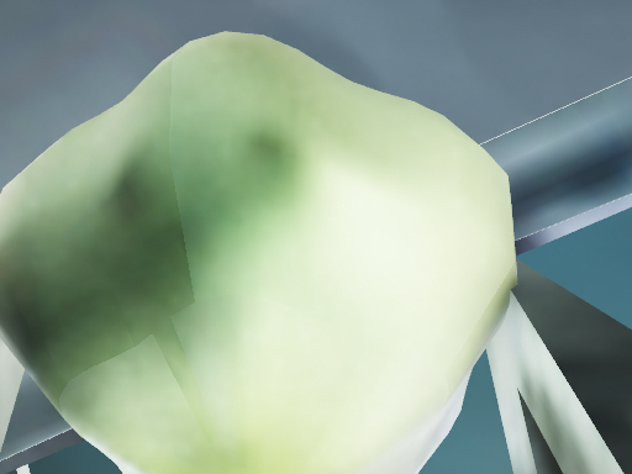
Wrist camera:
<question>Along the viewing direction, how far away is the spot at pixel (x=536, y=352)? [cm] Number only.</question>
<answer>11.8</answer>
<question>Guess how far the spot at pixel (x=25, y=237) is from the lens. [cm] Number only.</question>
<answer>12.6</answer>
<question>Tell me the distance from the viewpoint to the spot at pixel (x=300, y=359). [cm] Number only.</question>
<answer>11.5</answer>
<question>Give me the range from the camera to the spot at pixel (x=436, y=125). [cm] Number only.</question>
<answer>13.0</answer>
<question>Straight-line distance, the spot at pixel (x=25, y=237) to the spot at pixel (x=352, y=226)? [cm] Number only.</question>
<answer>3.3</answer>
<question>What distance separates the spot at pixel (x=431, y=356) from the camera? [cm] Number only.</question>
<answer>11.9</answer>
